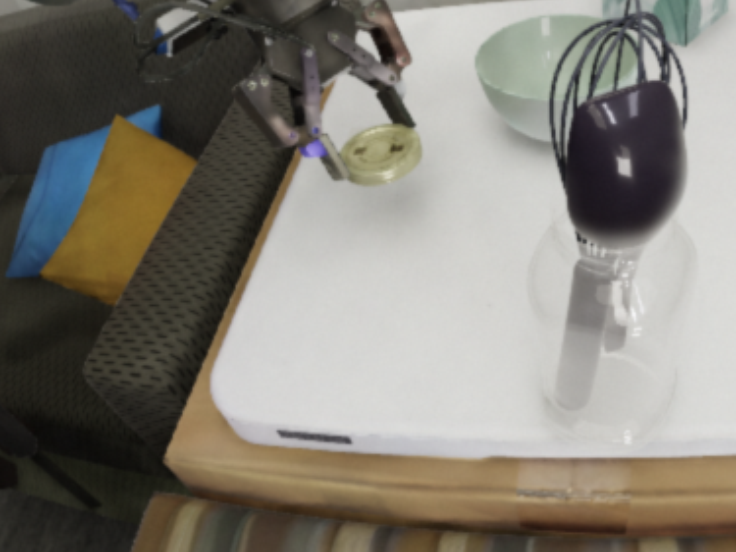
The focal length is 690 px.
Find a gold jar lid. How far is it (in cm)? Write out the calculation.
Pixel: (381, 154)
Edges: (347, 165), (419, 142)
Apparent span = sqrt((419 - 347)**2 + (165 - 142)**2) = 76 px
Actual span ~ 5.8 cm
Distance = focal length * actual span / apparent span = 690 * 5.8 / 76 = 52.7 cm
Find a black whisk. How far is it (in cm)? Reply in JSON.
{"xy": [629, 18], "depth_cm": 24.3}
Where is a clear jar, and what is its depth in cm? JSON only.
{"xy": [591, 352], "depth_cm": 31.2}
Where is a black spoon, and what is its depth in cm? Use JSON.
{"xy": [619, 177], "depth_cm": 24.4}
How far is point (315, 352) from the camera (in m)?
0.497
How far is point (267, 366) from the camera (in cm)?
49.7
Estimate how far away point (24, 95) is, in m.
1.119
